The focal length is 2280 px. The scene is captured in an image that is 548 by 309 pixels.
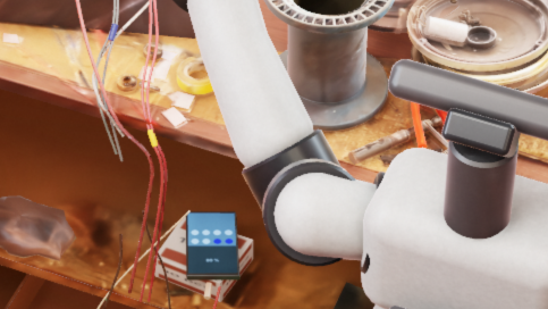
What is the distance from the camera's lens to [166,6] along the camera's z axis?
115.11 inches

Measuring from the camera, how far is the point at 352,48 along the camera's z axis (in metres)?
2.780

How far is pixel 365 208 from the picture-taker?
6.766 ft

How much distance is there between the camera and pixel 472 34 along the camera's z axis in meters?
2.891

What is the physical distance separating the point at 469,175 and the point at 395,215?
0.102 m

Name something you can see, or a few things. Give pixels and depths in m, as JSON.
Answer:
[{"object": "phone", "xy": [219, 256], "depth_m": 3.081}]

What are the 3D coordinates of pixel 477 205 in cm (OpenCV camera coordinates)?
(17.5, 4.4, 197.0)

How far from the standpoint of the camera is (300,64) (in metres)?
2.803

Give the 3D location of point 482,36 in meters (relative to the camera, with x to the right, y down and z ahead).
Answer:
(0.264, -0.148, 2.886)

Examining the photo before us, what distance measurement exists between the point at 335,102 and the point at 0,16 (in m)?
0.466

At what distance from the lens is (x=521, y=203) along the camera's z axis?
202.7 cm

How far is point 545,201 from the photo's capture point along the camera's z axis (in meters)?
2.029

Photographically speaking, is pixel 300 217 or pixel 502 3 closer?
pixel 300 217

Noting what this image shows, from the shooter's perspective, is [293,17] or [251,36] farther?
[293,17]

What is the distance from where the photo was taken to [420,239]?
6.614 feet

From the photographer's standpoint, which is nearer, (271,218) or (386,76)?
(271,218)

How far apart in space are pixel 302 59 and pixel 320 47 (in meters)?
0.038

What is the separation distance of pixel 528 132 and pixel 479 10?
101.4cm
